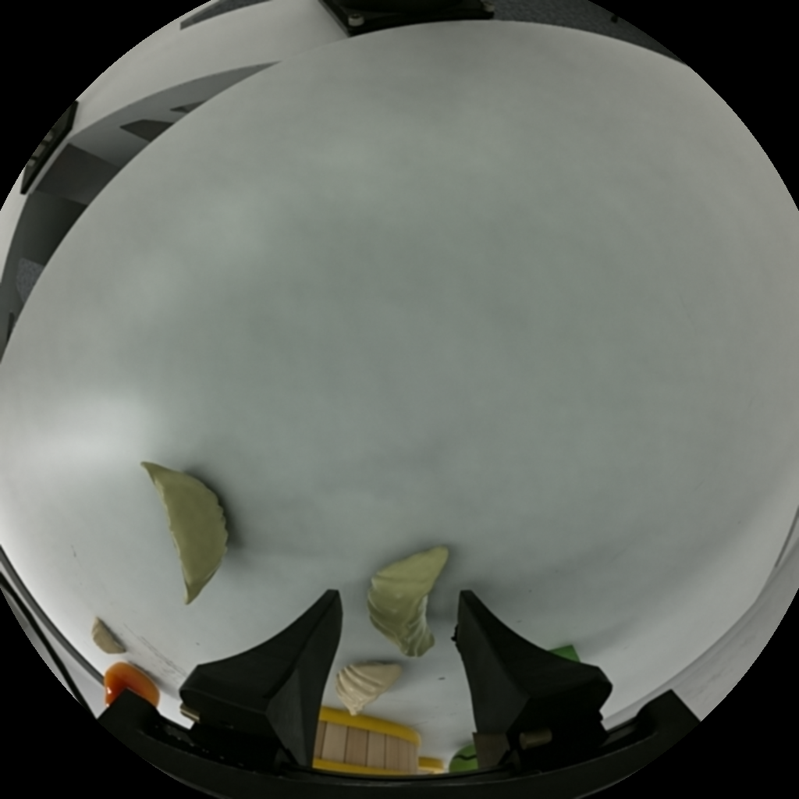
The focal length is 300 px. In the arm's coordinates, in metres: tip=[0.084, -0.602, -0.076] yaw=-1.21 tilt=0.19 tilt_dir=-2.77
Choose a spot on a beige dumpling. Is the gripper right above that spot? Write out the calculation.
Beige dumpling: pixel (351, 680)
Where the gripper would land: (398, 591)
Gap right in the picture ≈ -0.027 m
Gap up in the picture ≈ -0.073 m
Picture right, in the arm's axes = (cos(yaw), sin(yaw)) = (cos(-1.21), sin(-1.21)) = (0.353, -0.936)
Picture up, in the arm's axes = (-sin(yaw), cos(yaw)) = (0.936, 0.353)
Move = gap right × picture right + gap up × picture up = -0.027 × (0.353, -0.936) + (-0.073) × (0.936, 0.353) = (-0.078, 0.000) m
New position = tip + move = (0.084, -0.602) + (-0.078, 0.000) = (0.006, -0.602) m
Length of the move = √((-0.078)² + 0.000²) = 0.078 m
Lined up (within 0.02 m)? 0.078 ≥ 0.02, so no
